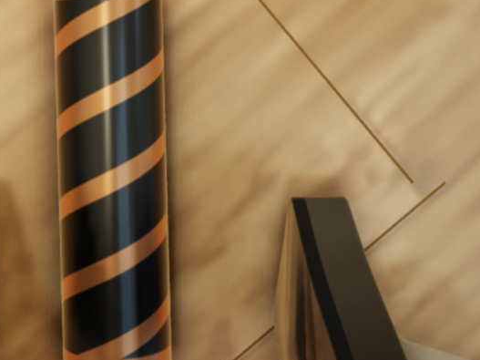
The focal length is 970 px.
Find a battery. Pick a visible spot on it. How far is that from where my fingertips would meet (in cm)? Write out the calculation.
Where the fingertips would meet: at (132, 257), depth ≈ 12.5 cm
Battery: at (132, 245), depth ≈ 12.0 cm
Ahead = object depth - fingertip depth = 12.0 - 12.5 = -0.5 cm
Right of the fingertips ≈ 0.0 cm
Down from the fingertips ≈ -0.2 cm
Straight-line distance = √(ahead² + right² + down²) = √((-0.5)² + 0.0² + (-0.2)²) = 0.5 cm
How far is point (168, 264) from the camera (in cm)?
12.5
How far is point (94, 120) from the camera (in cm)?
12.0
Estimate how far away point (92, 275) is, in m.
0.120
